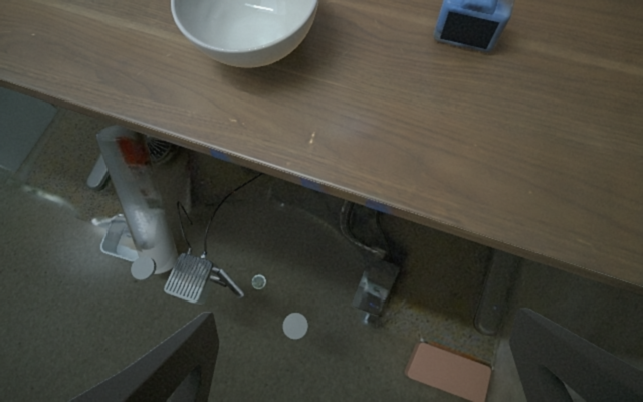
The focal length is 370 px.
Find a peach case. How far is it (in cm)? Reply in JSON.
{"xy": [436, 362], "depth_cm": 102.9}
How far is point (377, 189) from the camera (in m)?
0.348
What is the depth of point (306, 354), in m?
1.109
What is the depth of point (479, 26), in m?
0.363
